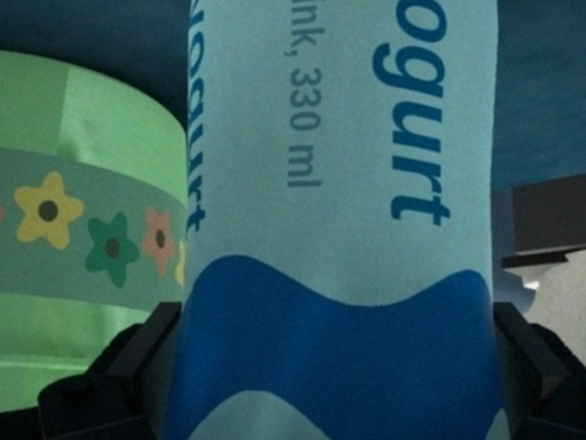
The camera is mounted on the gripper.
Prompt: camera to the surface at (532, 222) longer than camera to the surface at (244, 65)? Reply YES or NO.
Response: YES.

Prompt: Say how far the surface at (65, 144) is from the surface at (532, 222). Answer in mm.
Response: That's roughly 351 mm.

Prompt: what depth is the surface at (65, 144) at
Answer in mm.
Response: About 220 mm.

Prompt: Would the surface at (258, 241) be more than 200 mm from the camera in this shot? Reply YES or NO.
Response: NO.

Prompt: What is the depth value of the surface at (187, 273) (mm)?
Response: Roughly 130 mm.

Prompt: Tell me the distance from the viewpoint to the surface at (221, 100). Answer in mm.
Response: 128 mm from the camera.

